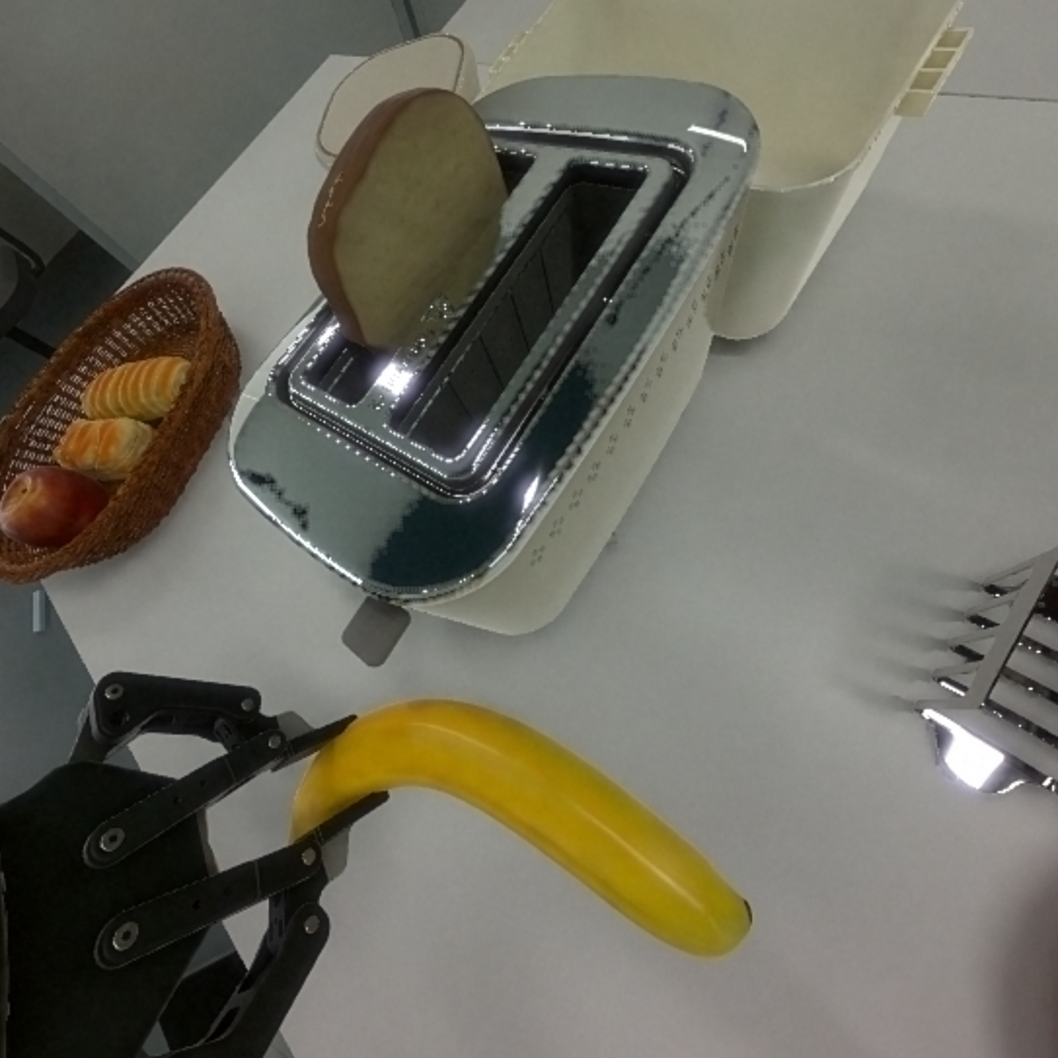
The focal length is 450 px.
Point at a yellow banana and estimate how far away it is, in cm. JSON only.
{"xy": [686, 903], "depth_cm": 14.3}
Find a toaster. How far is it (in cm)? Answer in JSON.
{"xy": [456, 509], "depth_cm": 14.9}
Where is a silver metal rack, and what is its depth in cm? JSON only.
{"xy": [975, 766], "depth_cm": 21.4}
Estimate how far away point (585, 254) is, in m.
0.234
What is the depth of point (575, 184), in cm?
20.1
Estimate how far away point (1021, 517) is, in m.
0.244
